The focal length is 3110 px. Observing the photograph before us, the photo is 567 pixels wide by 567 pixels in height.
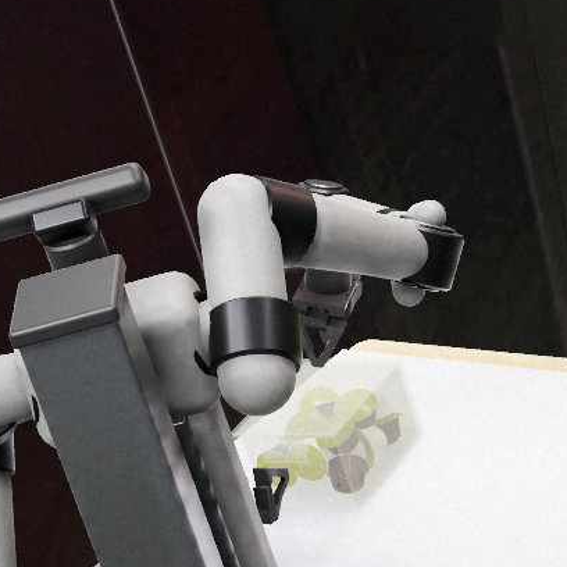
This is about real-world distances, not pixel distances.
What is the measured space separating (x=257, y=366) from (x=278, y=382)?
0.027m

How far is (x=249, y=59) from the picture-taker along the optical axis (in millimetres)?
5212

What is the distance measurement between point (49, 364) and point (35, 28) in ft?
6.428

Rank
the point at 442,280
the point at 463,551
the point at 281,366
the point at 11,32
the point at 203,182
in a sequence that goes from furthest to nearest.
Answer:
the point at 203,182, the point at 11,32, the point at 463,551, the point at 442,280, the point at 281,366

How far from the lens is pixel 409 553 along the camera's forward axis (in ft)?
12.114

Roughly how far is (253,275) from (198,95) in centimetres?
204.3

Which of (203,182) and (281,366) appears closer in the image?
(281,366)

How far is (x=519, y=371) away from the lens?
4.029 metres

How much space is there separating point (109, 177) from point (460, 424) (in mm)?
942

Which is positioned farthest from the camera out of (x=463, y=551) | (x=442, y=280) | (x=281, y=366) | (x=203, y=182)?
(x=203, y=182)

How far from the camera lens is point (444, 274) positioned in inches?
133.18

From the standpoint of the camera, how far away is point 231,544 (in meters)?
3.255

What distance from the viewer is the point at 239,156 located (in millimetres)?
5261

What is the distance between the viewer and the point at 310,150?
207.53 inches

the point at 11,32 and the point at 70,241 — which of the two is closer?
the point at 70,241

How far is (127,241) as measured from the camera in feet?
16.663

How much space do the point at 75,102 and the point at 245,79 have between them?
37.1 centimetres

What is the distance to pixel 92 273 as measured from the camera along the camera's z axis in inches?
121.24

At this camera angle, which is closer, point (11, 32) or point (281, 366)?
point (281, 366)

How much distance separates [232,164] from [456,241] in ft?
6.224

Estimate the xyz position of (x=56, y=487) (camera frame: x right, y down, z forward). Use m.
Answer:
(-0.373, 0.334, 5.114)

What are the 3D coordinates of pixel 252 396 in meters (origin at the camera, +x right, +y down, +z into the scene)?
(-0.032, 0.114, 3.141)

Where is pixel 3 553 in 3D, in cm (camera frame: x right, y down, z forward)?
(-29.7, 28.6, 330.1)
